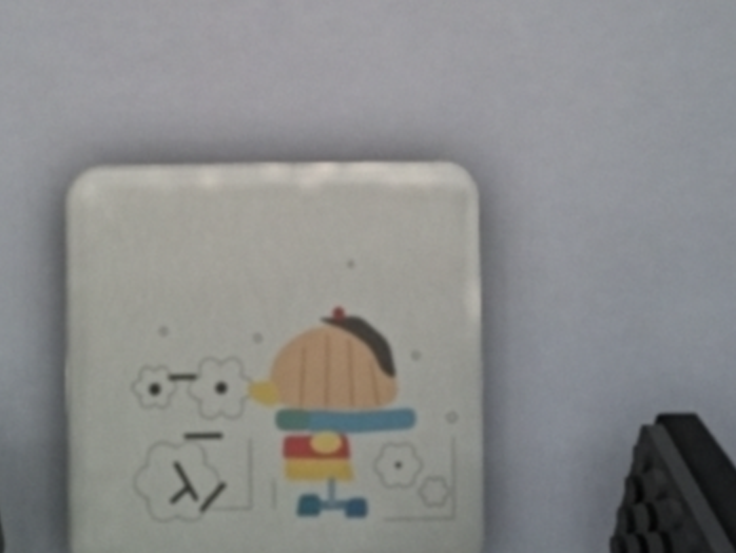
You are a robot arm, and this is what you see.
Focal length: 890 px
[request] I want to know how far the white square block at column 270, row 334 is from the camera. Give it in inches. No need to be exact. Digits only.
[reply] 5
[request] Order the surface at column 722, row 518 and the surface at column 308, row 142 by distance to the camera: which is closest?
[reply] surface at column 722, row 518
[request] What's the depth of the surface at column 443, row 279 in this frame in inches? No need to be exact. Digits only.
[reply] 5
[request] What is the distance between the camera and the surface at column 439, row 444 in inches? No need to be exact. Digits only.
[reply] 5
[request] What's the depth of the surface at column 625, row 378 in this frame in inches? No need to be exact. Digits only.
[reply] 5
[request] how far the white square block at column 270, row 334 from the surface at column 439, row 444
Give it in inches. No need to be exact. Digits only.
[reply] 1
